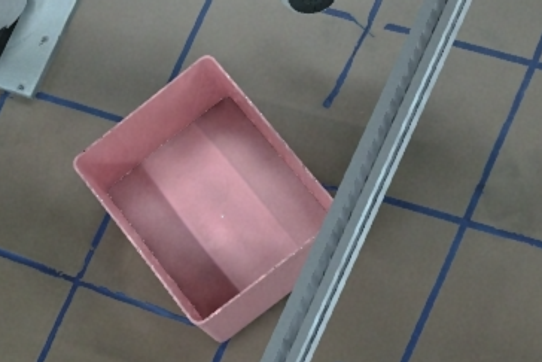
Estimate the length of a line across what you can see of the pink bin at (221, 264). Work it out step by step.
True size ≈ 33.4 cm
Opposite edges: (140, 106), (288, 293)
Size in pixels = √((288 − 140)² + (293 − 106)²) = 238 px
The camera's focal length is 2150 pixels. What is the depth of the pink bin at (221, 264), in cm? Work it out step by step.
Distance = focal length × true size / size in pixels = 2150 × 33.4 / 238 = 301.7 cm
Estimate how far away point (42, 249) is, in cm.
302.2
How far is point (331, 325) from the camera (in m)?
2.818
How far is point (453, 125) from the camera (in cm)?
285.3
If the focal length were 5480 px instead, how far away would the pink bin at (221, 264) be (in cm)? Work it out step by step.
Distance = focal length × true size / size in pixels = 5480 × 33.4 / 238 = 769.0 cm
